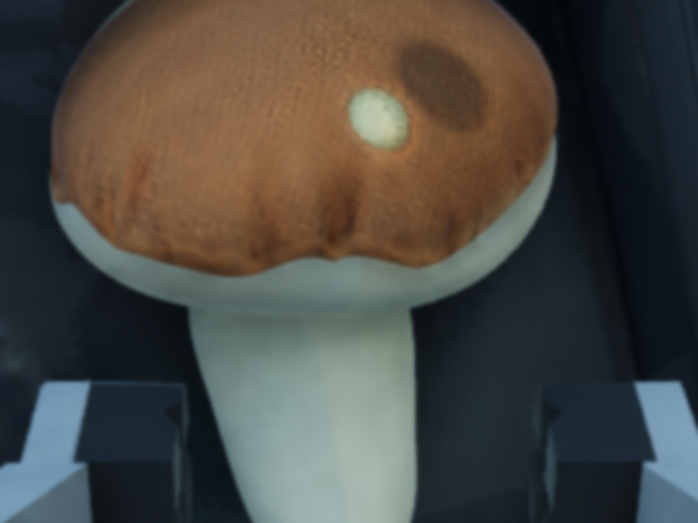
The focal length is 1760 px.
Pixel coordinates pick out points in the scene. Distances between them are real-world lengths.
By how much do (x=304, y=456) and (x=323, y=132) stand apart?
52 millimetres

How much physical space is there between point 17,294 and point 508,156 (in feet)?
0.236

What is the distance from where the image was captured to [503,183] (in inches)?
6.63

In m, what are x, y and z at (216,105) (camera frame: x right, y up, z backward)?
(-0.012, 0.014, -0.161)

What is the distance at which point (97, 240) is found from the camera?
173mm

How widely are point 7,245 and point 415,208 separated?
6.7cm

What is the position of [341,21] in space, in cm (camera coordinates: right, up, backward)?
(-0.1, 2.2, -16.4)

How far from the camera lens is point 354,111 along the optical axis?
15.9 cm

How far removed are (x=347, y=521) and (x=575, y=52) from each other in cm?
6.1

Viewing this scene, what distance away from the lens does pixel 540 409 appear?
17.8 centimetres

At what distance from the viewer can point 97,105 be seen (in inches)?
6.67

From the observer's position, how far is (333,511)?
20.0 cm

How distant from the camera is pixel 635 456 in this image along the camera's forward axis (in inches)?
6.55

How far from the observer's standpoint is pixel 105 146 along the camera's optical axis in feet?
0.545

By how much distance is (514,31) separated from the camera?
17.7 centimetres

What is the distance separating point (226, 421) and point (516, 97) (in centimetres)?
5.6

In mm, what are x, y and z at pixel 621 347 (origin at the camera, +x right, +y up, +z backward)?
(35, -11, -225)
